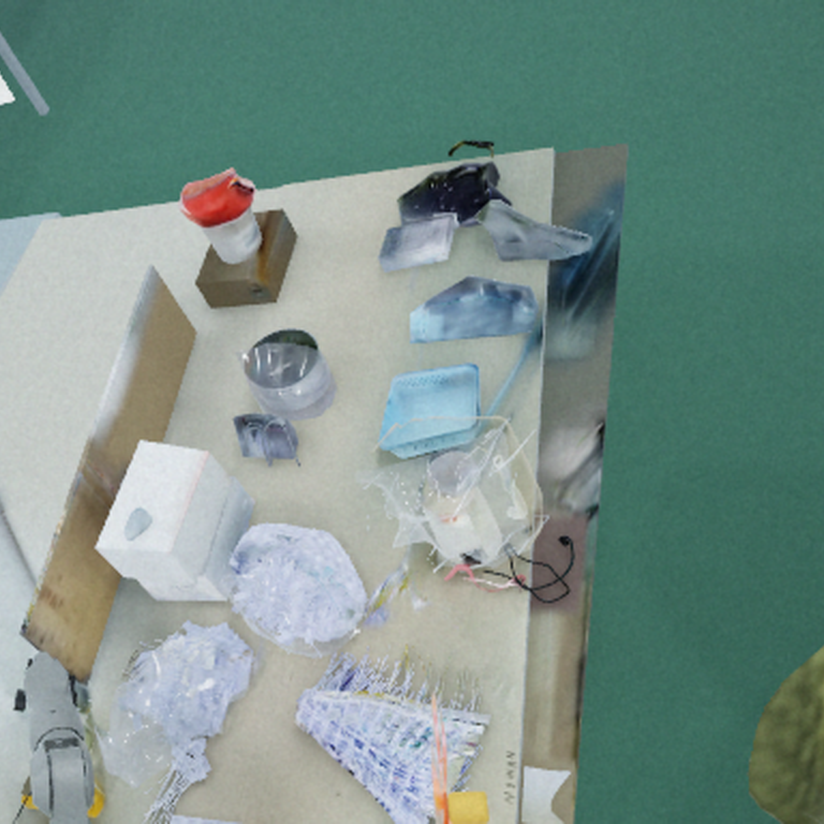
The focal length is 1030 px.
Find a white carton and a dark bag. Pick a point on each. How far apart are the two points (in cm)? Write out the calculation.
White carton: at (179, 522), depth ≈ 243.5 cm
Dark bag: at (443, 196), depth ≈ 310.6 cm
Difference in the image plane ≈ 116.3 cm
Depth difference = 310.6 − 243.5 = 67.1 cm
Straight-line distance = √(difference in the image plane² + depth difference²) = √(116.3² + 67.1²) = 134.3 cm
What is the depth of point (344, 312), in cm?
310.0
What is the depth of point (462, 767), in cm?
212.4
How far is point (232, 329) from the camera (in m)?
3.24
